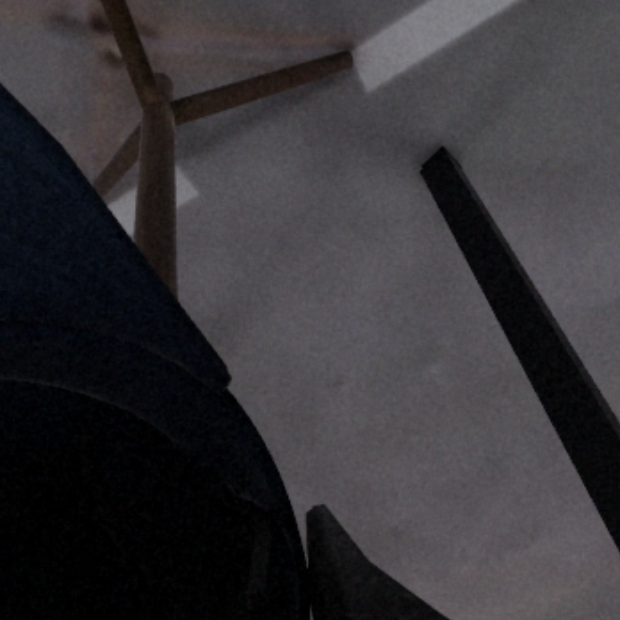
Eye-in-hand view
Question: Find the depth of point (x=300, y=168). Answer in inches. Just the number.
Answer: 37.1

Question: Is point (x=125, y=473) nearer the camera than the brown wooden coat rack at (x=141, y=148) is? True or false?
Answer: true

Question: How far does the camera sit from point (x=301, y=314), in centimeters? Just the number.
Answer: 110.0

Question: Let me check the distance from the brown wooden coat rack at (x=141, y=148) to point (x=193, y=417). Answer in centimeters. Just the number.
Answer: 49.8

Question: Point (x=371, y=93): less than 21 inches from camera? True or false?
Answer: false

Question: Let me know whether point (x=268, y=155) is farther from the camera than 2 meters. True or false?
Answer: false

